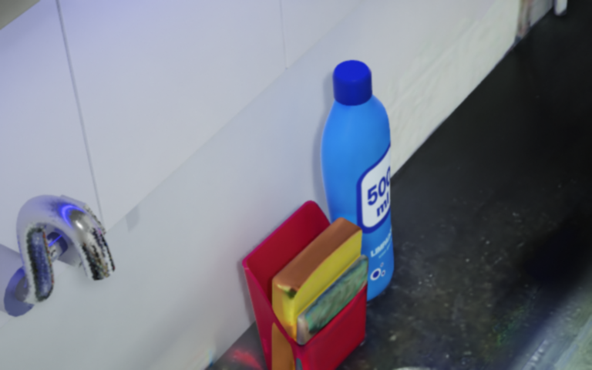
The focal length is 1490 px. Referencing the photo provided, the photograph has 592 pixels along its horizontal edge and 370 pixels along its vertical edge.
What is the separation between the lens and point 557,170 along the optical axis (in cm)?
127.1

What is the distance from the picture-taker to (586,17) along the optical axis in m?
1.434

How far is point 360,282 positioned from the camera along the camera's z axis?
1094mm

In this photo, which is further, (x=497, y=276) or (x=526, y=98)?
(x=526, y=98)

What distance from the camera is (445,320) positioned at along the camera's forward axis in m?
1.150

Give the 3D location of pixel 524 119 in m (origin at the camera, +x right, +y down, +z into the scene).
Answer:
(0.203, -0.058, 1.325)

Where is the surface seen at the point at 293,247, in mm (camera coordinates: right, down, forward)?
(-2, 46, 1098)

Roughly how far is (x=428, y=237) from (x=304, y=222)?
0.160 metres

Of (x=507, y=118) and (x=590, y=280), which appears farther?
(x=507, y=118)

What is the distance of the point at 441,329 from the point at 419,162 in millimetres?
197

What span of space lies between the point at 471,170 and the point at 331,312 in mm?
260

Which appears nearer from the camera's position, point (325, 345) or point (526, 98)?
point (325, 345)

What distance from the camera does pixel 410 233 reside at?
1225 millimetres

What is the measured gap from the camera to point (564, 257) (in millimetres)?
1193

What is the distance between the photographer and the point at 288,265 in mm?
1047

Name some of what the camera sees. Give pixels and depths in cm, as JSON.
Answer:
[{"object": "red sponge holder", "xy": [299, 223], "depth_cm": 109.4}, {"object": "yellow sponge", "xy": [338, 253], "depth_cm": 105.9}]

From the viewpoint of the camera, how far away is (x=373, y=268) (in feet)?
3.760

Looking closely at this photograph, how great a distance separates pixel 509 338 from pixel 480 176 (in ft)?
0.616
